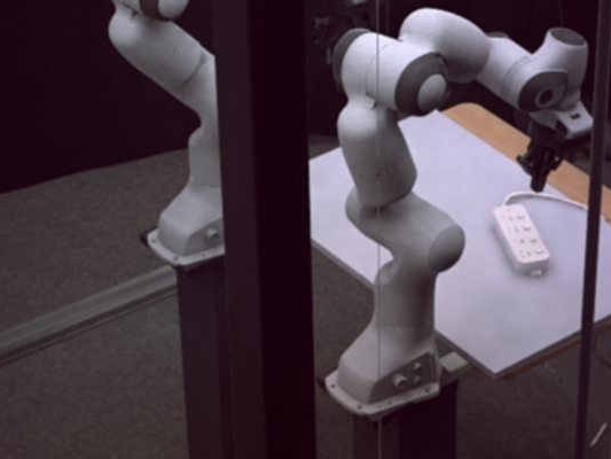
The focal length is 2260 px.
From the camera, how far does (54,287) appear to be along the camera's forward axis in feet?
18.682

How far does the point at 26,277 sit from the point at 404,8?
131.1cm

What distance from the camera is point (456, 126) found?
4.958 meters

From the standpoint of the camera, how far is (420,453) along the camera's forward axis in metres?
4.259

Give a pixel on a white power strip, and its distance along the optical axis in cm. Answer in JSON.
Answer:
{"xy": [531, 243], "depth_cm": 452.9}

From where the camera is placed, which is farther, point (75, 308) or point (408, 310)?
point (75, 308)

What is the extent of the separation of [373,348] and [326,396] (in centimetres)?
119.2

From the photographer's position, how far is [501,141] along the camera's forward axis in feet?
16.201

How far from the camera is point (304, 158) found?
8.775 feet

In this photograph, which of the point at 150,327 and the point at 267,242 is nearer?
the point at 267,242

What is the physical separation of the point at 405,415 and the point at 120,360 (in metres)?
1.409

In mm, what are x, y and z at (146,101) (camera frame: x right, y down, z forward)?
(-429, -344, 6082)

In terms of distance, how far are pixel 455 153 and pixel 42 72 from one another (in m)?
1.474

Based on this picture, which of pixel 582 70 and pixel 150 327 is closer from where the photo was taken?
pixel 582 70

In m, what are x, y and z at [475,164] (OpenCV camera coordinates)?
(0.363, -0.139, 4.833)

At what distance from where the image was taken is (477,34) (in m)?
3.913

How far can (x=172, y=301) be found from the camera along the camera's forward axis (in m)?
5.635

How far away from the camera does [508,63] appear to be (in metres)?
4.115
